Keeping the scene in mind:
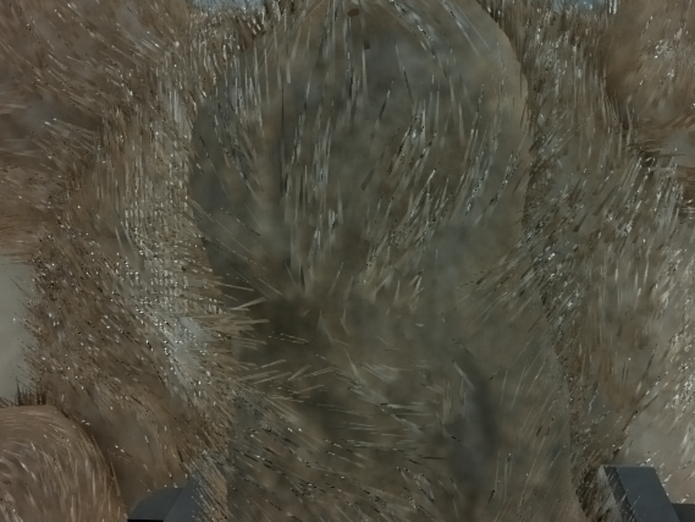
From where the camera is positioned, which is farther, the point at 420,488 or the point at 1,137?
the point at 1,137

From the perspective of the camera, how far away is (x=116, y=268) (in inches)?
7.19

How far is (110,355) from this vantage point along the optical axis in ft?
0.583

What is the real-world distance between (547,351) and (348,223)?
31 mm

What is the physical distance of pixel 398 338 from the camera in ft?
0.320

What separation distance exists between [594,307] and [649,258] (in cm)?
1.2

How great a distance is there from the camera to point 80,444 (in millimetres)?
183

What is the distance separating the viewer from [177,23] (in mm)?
206

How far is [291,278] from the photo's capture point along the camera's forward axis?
0.301ft

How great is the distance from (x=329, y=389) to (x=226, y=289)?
0.013 metres

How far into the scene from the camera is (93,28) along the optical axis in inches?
7.74

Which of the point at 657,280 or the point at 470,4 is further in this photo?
the point at 657,280

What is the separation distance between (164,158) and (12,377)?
0.135 metres

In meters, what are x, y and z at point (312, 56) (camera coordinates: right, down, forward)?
(-0.003, -0.016, 0.092)

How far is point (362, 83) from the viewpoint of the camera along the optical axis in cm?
9.0

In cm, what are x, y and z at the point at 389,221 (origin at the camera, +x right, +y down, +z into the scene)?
(0.3, -0.3, 9.1)

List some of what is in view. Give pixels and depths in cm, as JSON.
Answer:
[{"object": "plush toy", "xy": [467, 286], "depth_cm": 9.8}]

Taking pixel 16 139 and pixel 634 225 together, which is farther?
pixel 16 139
